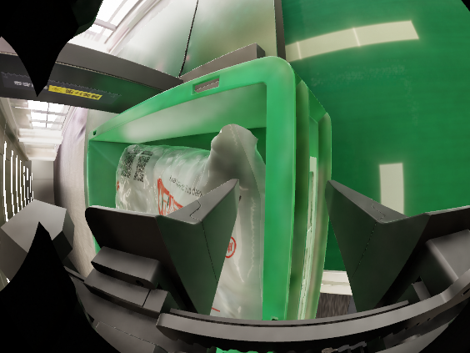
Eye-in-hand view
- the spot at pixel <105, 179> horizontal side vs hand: left
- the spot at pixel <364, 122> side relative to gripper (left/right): right
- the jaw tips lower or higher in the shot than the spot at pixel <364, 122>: lower
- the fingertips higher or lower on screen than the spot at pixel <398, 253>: higher
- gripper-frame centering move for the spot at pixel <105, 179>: 32.3 centimetres left, 8.7 centimetres down
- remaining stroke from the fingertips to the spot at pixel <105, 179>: 16.3 centimetres
